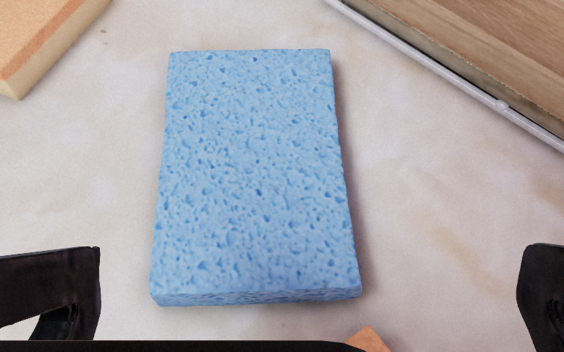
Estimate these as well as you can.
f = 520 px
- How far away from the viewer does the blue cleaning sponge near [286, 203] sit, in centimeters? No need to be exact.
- Approx. 20 centimeters.
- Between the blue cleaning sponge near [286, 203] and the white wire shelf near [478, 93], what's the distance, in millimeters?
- Approx. 109 millimeters.
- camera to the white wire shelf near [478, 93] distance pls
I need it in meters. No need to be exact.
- Approx. 0.24 meters.
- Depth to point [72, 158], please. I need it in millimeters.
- Approx. 224 millimeters.
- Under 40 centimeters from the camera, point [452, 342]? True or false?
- True.
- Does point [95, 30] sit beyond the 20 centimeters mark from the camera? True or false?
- True.
